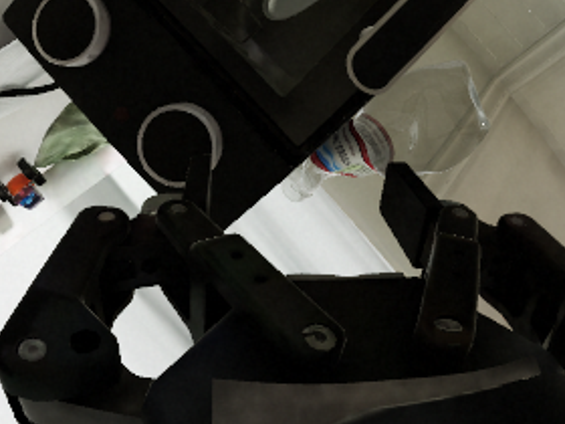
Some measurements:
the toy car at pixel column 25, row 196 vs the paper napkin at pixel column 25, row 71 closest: the paper napkin
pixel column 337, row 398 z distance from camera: 70 millimetres
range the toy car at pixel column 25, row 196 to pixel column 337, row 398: 458 millimetres
